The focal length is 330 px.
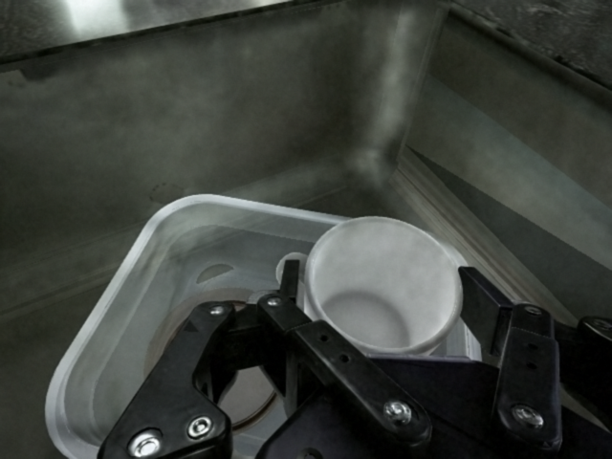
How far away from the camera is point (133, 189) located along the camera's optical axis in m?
0.222

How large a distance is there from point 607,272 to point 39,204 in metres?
0.311

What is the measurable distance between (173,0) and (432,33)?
15.3cm

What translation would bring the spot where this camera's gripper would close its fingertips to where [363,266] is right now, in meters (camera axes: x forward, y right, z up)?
(0.034, 0.001, 0.000)

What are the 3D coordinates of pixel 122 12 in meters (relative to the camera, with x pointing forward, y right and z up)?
(0.176, -0.096, 0.114)

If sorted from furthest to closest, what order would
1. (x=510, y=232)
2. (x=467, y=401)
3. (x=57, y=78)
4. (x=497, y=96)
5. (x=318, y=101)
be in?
(x=318, y=101) > (x=510, y=232) > (x=497, y=96) > (x=57, y=78) > (x=467, y=401)

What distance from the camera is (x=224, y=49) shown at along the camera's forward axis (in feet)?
0.612

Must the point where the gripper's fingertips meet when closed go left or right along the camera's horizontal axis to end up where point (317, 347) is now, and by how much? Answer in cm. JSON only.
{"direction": "left", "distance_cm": 3.1}

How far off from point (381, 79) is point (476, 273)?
0.532ft

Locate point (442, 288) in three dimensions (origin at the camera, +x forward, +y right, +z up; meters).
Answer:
(0.159, 0.065, -0.028)

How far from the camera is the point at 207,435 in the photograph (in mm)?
65

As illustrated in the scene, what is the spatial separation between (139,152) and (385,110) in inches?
7.05

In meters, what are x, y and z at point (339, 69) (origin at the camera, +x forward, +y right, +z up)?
(0.231, 0.023, 0.111)

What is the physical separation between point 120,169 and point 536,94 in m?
0.235

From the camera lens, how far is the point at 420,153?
0.831ft

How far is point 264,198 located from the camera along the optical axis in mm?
278

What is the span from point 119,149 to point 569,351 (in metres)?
0.232

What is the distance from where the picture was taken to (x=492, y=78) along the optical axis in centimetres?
18.2

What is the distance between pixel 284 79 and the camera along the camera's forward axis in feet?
0.712

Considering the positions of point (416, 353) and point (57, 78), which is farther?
point (57, 78)

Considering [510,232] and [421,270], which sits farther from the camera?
[510,232]

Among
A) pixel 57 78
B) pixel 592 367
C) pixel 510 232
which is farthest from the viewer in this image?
pixel 510 232

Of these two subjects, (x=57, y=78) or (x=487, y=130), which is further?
(x=487, y=130)

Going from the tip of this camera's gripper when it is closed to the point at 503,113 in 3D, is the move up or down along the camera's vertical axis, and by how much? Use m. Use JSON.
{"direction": "up", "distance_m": 0.086}

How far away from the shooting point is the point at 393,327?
0.708ft

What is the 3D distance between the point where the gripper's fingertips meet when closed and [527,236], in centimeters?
10.2

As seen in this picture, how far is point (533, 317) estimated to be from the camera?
0.357 ft
